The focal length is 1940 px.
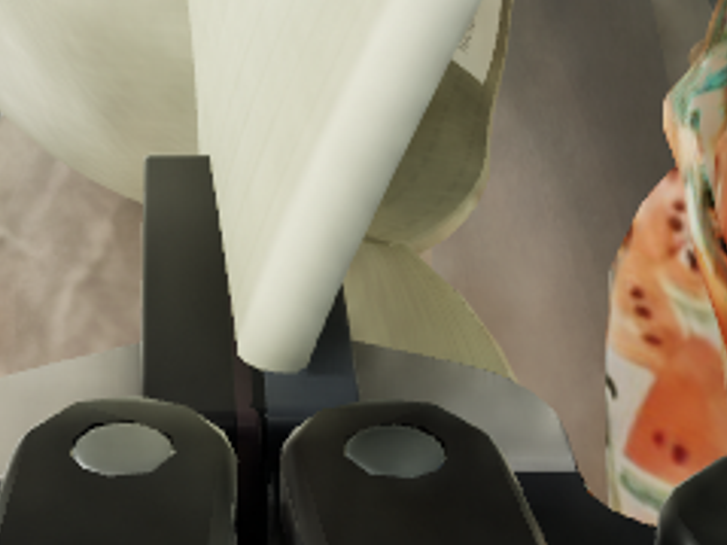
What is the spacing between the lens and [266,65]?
125mm

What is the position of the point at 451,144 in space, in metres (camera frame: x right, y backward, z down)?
(0.013, -0.296, -0.019)

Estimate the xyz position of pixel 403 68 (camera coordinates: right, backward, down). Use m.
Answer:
(0.002, -0.105, -0.011)

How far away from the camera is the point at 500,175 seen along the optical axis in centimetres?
62.8

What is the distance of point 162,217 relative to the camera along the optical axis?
129 mm

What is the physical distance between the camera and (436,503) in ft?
0.319

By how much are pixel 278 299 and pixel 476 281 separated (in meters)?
0.502

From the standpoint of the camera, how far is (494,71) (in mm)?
321

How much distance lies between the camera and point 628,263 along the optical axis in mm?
544

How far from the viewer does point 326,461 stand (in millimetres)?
100

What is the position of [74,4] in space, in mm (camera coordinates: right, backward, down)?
(-29, -191, -27)

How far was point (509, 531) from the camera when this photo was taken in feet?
0.313

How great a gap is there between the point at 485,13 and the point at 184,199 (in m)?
0.201

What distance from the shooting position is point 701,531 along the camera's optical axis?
0.096 metres
